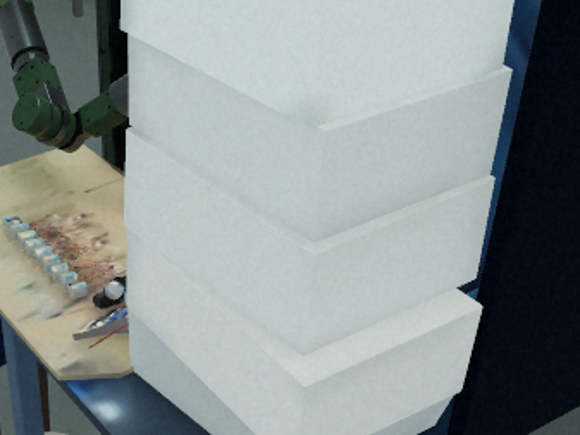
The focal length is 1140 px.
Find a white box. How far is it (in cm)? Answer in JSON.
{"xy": [277, 265], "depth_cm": 120.7}
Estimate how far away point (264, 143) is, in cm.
116.7
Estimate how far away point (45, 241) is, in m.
1.83
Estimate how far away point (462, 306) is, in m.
1.29
